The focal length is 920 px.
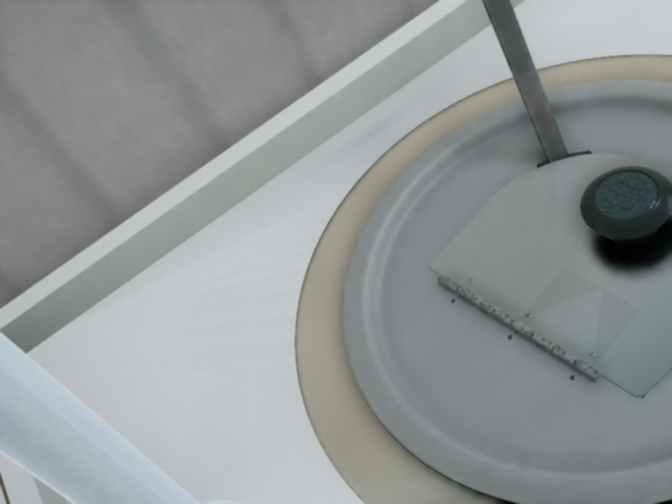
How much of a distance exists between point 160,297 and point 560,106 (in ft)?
0.842

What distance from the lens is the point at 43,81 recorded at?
49.6 centimetres

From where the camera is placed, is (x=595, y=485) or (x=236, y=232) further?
(x=236, y=232)

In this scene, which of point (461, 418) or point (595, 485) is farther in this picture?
point (461, 418)

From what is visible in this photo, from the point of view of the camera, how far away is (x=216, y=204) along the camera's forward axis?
1.860 feet

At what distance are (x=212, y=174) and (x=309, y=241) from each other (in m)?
0.075

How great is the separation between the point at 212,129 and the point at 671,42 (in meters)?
0.274

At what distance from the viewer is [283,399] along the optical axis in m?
0.475

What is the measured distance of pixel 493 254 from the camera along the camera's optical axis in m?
0.474

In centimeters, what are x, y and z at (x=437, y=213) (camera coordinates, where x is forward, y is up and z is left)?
(50.6, 2.1, -5.5)

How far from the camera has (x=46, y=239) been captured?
55.5cm

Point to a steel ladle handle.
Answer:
[542, 115]

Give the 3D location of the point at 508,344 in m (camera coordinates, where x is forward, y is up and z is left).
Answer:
(0.442, -0.044, -0.083)

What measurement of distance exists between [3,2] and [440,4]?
0.852 ft

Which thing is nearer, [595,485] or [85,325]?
[595,485]

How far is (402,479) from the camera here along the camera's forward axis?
42.1cm

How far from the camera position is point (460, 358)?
446 mm

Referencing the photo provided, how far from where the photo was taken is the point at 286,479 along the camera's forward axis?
44.7 centimetres
